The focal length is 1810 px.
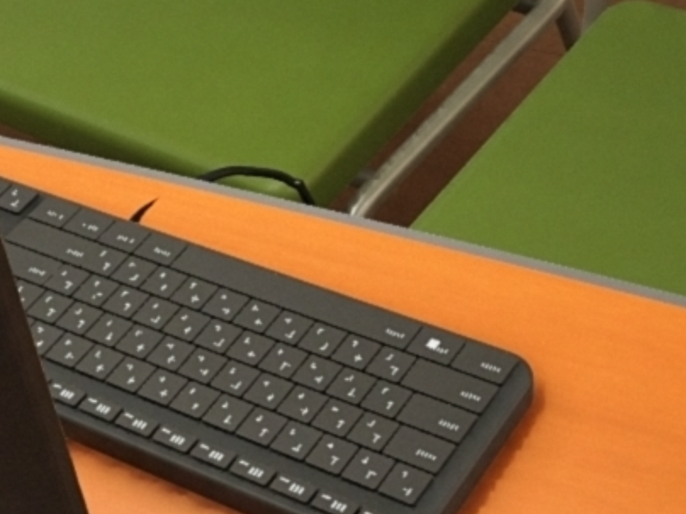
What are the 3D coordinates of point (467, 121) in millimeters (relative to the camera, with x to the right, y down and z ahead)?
(145, -158, 2113)

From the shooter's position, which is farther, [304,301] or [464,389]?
[304,301]

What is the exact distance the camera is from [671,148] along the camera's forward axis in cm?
135.9

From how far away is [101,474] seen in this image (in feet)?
2.678

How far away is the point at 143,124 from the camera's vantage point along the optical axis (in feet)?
4.793

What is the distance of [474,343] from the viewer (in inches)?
32.40

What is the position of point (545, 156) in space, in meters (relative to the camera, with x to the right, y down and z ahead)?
(0.152, -0.075, 1.370)

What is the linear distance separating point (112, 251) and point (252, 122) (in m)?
0.559

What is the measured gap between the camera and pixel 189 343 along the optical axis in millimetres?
845

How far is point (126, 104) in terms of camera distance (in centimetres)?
148.3

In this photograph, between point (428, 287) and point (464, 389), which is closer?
point (464, 389)

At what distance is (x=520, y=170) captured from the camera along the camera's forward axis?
1.363 m

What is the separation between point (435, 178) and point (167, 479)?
127.2 cm

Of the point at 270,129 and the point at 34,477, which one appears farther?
the point at 270,129

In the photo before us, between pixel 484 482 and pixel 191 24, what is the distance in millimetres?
844

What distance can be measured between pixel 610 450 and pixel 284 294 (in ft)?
0.568

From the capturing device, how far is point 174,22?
1.557 meters

